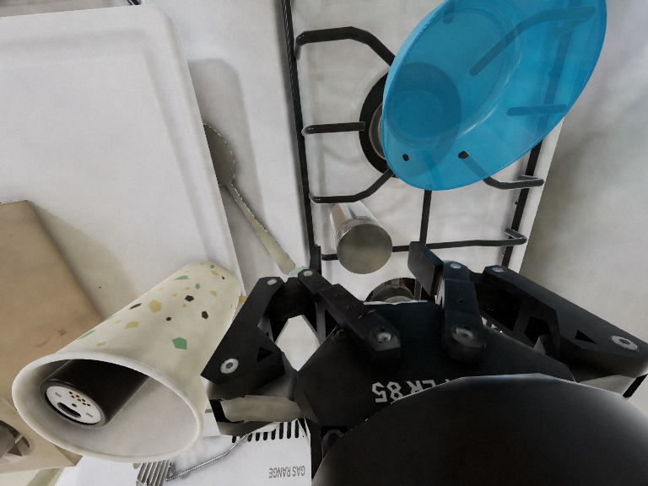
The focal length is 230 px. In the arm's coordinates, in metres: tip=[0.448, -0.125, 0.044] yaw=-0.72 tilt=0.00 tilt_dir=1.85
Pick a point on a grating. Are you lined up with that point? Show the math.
Grating: at (317, 37)
Where the gripper would land: (362, 250)
Error right in the image ≈ -0.027 m
Error up in the image ≈ 0.145 m
Image right, in the arm's axes = (cos(yaw), sin(yaw)) = (cos(-0.72), sin(-0.72)) = (0.752, -0.659)
Image up, in the arm's axes = (-sin(yaw), cos(yaw)) = (0.659, 0.752)
Move = error right × image right + error up × image up = -0.027 × (0.752, -0.659) + 0.145 × (0.659, 0.752) = (0.075, 0.127) m
Goal = tip + move = (0.448, -0.125) + (0.075, 0.127) = (0.523, 0.002) m
Distance to move = √(0.075² + 0.127²) = 0.147 m
Lined up (within 0.02 m)? 0.147 ≥ 0.02, so no
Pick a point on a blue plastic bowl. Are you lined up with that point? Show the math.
Blue plastic bowl: at (477, 52)
Where the gripper would land: (362, 250)
Error right in the image ≈ 0.082 m
Error up in the image ≈ 0.130 m
Image right, in the arm's axes = (cos(yaw), sin(yaw)) = (cos(-0.72), sin(-0.72)) = (0.752, -0.659)
Image up, in the arm's axes = (-sin(yaw), cos(yaw)) = (0.659, 0.752)
Move = error right × image right + error up × image up = 0.082 × (0.752, -0.659) + 0.130 × (0.659, 0.752) = (0.147, 0.044) m
Goal = tip + move = (0.448, -0.125) + (0.147, 0.044) = (0.595, -0.081) m
Distance to move = √(0.147² + 0.044²) = 0.153 m
Lined up (within 0.02 m)? 0.153 ≥ 0.02, so no
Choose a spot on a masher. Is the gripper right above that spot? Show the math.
Masher: at (170, 463)
Where the gripper would land: (362, 250)
Error right in the image ≈ -0.240 m
Error up in the image ≈ -0.297 m
Image right, in the arm's axes = (cos(yaw), sin(yaw)) = (cos(-0.72), sin(-0.72)) = (0.752, -0.659)
Image up, in the arm's axes = (-sin(yaw), cos(yaw)) = (0.659, 0.752)
Move = error right × image right + error up × image up = -0.240 × (0.752, -0.659) + (-0.297) × (0.659, 0.752) = (-0.376, -0.065) m
Goal = tip + move = (0.448, -0.125) + (-0.376, -0.065) = (0.072, -0.190) m
Distance to move = √((-0.376)² + (-0.065)²) = 0.382 m
Lined up (within 0.02 m)? 0.382 ≥ 0.02, so no
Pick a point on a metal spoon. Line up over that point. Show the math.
Metal spoon: at (217, 142)
Where the gripper would land: (362, 250)
Error right in the image ≈ -0.119 m
Error up in the image ≈ 0.082 m
Image right, in the arm's axes = (cos(yaw), sin(yaw)) = (cos(-0.72), sin(-0.72)) = (0.752, -0.659)
Image up, in the arm's axes = (-sin(yaw), cos(yaw)) = (0.659, 0.752)
Move = error right × image right + error up × image up = -0.119 × (0.752, -0.659) + 0.082 × (0.659, 0.752) = (-0.035, 0.140) m
Goal = tip + move = (0.448, -0.125) + (-0.035, 0.140) = (0.413, 0.015) m
Distance to move = √((-0.035)² + 0.140²) = 0.144 m
Lined up before moving (within 0.02 m)? 0.144 ≥ 0.02, so no
